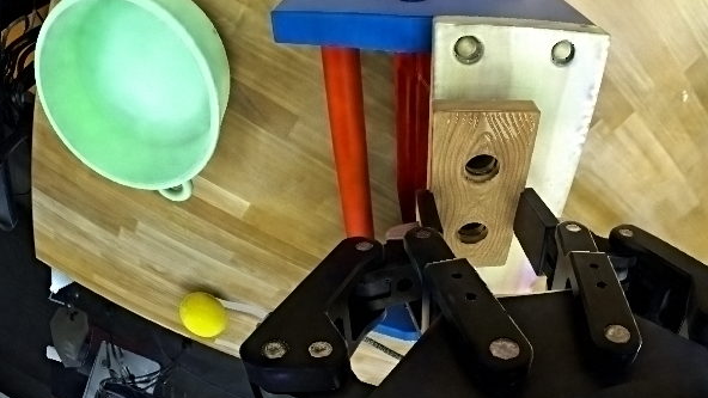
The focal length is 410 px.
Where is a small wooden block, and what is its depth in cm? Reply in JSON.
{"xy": [456, 139], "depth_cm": 14.7}
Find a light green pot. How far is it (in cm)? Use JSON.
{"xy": [133, 57], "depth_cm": 25.3}
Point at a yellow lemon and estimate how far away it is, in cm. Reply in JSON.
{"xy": [194, 312], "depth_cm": 41.0}
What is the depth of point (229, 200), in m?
0.35
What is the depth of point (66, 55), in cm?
22.1
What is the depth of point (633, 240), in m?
0.12
